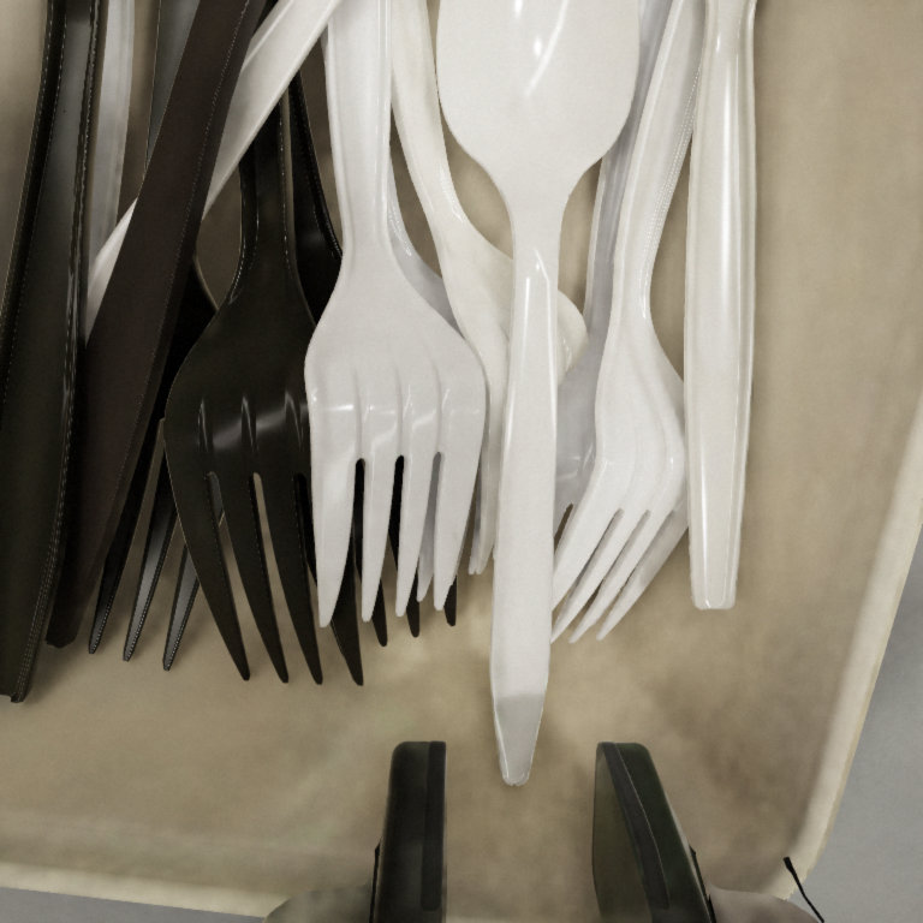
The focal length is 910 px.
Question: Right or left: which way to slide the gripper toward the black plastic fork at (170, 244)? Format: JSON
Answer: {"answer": "left"}

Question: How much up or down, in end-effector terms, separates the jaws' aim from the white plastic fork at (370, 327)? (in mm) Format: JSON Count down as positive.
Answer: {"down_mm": -64}

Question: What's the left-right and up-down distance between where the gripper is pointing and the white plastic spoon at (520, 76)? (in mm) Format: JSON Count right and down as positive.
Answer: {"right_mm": 1, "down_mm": -101}

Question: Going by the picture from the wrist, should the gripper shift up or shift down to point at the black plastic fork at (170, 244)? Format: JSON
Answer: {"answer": "up"}

